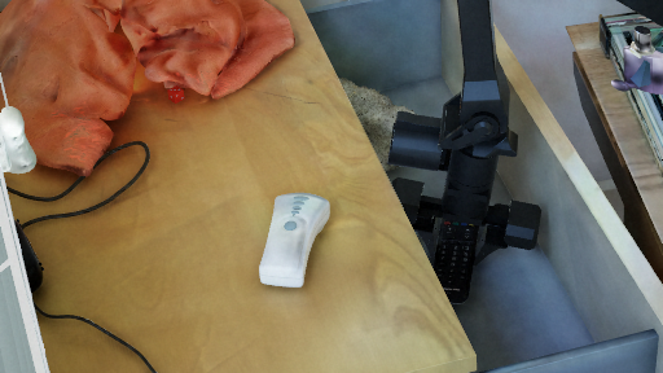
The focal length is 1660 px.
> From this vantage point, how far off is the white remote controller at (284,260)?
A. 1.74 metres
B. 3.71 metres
A. 1.74 metres
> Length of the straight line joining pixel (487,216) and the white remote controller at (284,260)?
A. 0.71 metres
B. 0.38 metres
B. 0.38 metres
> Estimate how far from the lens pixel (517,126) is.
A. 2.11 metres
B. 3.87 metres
A. 2.11 metres
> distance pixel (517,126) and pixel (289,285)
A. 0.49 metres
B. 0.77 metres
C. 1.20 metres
A. 0.49 metres
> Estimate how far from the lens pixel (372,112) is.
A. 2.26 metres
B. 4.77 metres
A. 2.26 metres
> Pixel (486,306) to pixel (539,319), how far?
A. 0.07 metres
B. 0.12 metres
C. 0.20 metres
A. 0.07 metres
